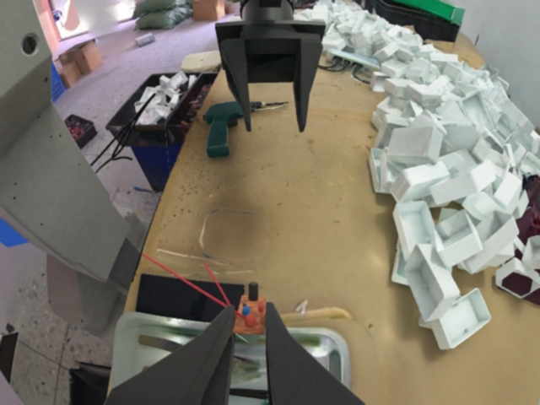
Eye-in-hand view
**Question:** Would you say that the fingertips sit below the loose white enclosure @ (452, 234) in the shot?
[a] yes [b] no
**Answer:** a

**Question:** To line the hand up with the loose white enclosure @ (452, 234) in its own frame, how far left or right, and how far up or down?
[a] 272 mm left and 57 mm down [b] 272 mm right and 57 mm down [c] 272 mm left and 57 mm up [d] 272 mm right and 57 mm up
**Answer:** b

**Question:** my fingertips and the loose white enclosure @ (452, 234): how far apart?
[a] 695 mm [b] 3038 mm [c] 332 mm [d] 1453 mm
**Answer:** c

